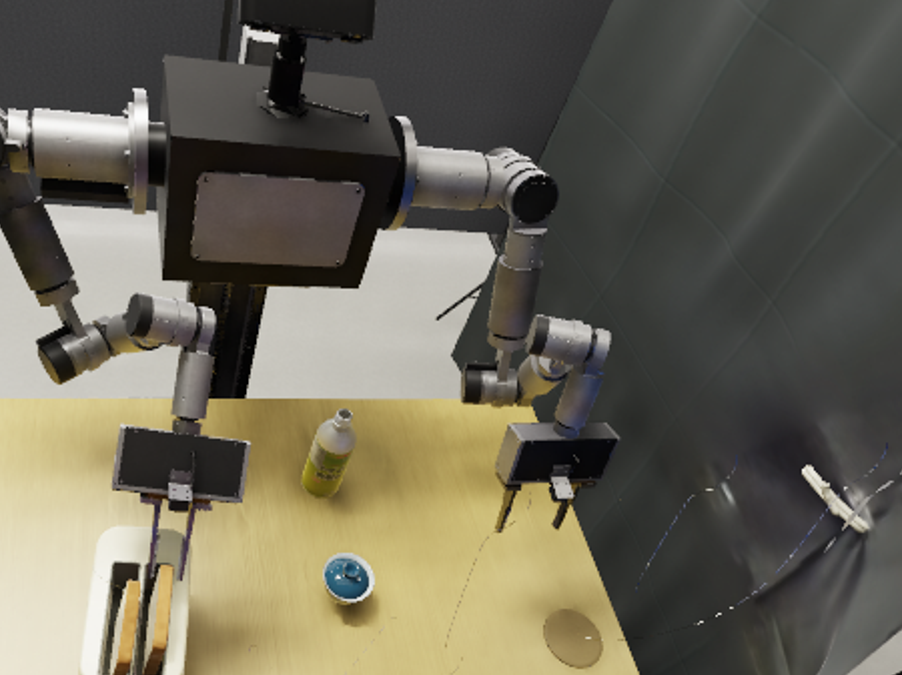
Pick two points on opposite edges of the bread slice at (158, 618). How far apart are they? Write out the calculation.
Real span ≈ 14.1 cm
Edges: (153, 674), (164, 564)
Span in pixels = √((164 − 153)² + (674 − 564)²) = 111 px
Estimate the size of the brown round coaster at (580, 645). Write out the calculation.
Real span ≈ 10.3 cm
Edges: (549, 615), (596, 662)
Span in pixels = √((596 − 549)² + (662 − 615)²) = 66 px
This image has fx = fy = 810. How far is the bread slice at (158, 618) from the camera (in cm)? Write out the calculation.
Distance from the camera = focal length × real span / span in pixels = 810 × 14.1 / 111 = 102.9 cm
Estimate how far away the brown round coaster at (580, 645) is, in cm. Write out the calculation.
Distance from the camera = focal length × real span / span in pixels = 810 × 10.3 / 66 = 126.4 cm
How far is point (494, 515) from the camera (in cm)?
144.6
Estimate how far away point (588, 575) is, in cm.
141.1
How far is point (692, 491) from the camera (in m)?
1.760
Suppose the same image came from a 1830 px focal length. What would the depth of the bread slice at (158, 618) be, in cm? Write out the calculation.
Distance from the camera = focal length × real span / span in pixels = 1830 × 14.1 / 111 = 232.5 cm
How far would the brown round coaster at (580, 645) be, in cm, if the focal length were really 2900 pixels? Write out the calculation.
Distance from the camera = focal length × real span / span in pixels = 2900 × 10.3 / 66 = 452.6 cm
